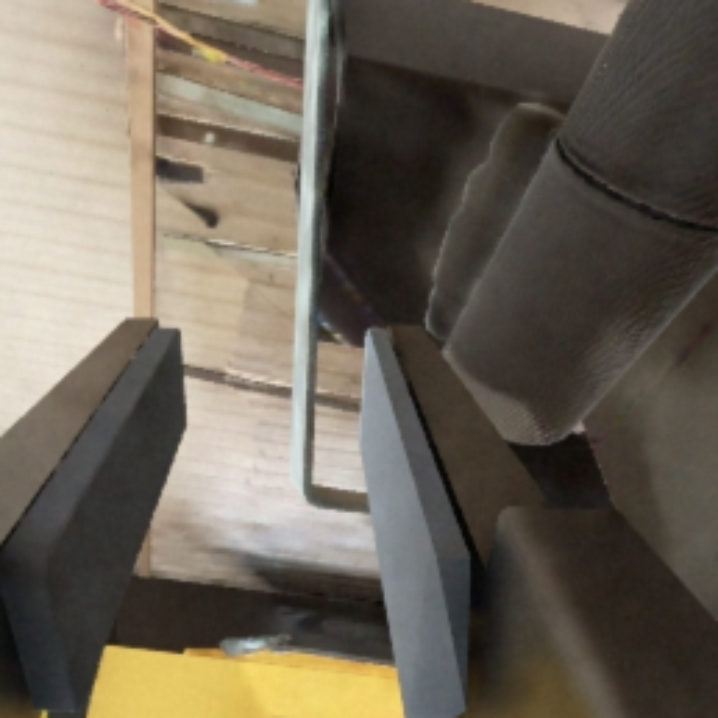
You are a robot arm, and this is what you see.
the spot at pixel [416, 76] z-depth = 0.11 m.
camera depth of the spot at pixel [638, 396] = 0.14 m.
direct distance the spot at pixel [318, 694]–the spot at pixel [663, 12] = 1.31 m.
